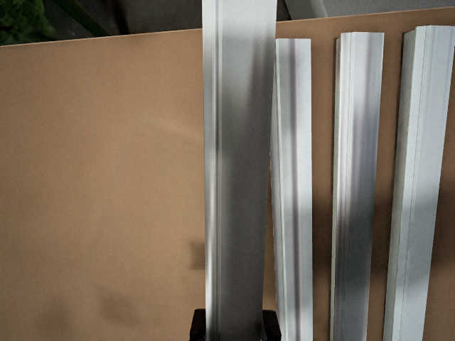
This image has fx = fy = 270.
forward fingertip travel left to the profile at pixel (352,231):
47 millimetres
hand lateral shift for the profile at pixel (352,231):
87 millimetres right
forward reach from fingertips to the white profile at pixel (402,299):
45 millimetres
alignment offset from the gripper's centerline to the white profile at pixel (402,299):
131 millimetres right; 21 millimetres down
